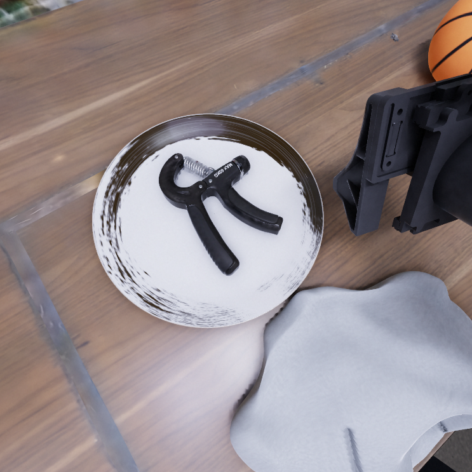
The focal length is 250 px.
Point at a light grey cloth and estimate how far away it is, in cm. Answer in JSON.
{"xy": [380, 417], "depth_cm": 19.4}
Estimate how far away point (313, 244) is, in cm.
28.2
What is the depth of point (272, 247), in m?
0.290
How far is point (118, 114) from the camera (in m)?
0.321
